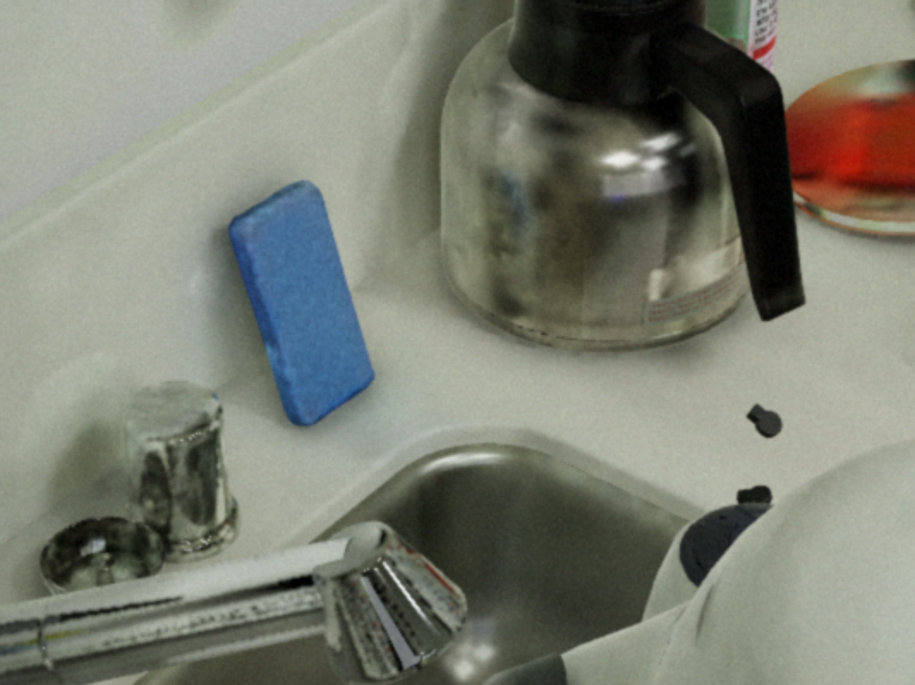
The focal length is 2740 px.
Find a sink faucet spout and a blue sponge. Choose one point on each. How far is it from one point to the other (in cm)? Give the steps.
Sink faucet spout: at (167, 624), depth ≈ 97.9 cm
Blue sponge: at (320, 297), depth ≈ 128.5 cm
Difference across the image ≈ 12.5 cm
Depth difference = 128.5 − 97.9 = 30.6 cm
Distance = √(difference across the image² + depth difference²) = √(12.5² + 30.6²) = 33.1 cm
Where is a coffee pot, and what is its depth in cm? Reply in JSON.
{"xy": [651, 114], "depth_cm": 129.6}
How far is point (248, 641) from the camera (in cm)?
97.2
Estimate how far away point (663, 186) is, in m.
1.29
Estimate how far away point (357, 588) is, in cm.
94.2
